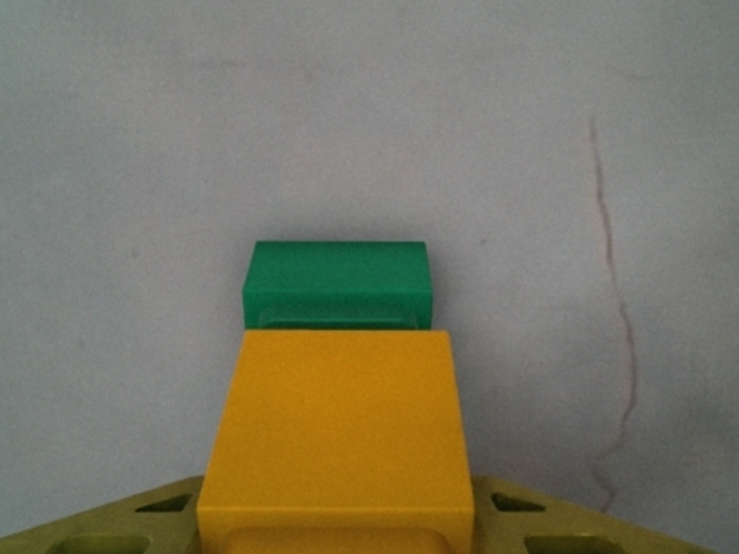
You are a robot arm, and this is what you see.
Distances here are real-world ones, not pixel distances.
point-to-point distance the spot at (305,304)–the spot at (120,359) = 5 cm
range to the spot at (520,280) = 15 cm
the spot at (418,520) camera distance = 9 cm
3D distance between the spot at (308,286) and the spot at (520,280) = 4 cm
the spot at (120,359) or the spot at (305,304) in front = the spot at (305,304)
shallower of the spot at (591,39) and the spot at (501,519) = the spot at (501,519)
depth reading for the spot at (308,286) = 13 cm
